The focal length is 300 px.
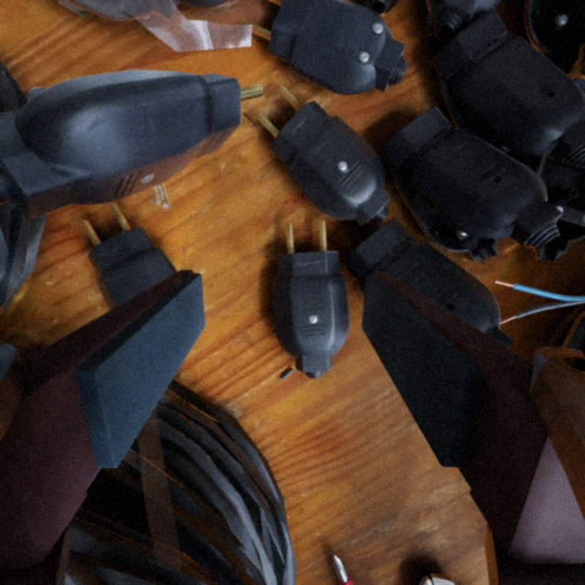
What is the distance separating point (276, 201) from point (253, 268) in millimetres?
43

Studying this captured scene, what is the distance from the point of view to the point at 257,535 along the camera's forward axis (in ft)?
0.534

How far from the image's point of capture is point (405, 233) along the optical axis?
16.9 cm

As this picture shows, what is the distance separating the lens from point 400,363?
0.233 feet

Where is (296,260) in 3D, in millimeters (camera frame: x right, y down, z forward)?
(2, -18, 167)

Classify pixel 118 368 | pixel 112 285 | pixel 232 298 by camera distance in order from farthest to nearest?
1. pixel 232 298
2. pixel 112 285
3. pixel 118 368

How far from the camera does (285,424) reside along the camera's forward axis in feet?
0.648

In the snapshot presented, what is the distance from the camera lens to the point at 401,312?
71 mm

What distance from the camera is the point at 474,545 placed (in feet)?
0.682

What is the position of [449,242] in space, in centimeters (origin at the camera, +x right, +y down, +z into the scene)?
(9.4, -3.0, 18.3)

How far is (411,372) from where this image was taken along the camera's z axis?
2.55 inches

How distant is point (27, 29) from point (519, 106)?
0.269 meters

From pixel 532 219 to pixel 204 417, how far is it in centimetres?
19.2

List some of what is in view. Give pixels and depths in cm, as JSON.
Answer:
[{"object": "black electrical connector", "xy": [512, 201], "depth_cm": 13.4}, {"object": "black plug", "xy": [311, 315], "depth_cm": 16.7}]

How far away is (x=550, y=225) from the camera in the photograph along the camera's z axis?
0.426ft

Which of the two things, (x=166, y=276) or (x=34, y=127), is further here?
(x=166, y=276)

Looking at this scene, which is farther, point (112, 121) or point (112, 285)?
point (112, 285)

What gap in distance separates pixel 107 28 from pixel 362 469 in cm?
31.1
